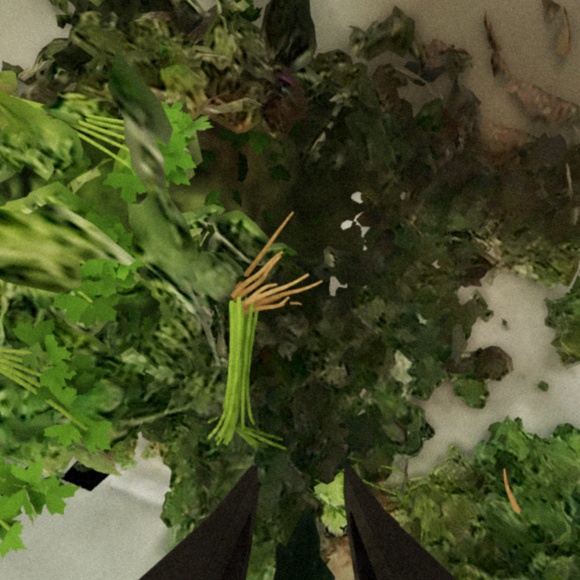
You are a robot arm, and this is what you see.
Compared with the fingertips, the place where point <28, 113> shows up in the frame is higher.
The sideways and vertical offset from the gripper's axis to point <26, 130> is 0.126 m to the left and 0.152 m up.
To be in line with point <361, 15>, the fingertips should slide 0.035 m to the right.
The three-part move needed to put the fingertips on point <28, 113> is 0.121 m to the left, 0.158 m up and 0.024 m forward.
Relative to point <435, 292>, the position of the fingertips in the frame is lower.
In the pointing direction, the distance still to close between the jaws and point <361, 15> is 0.066 m.
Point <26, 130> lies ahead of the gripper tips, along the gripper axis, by 0.027 m.
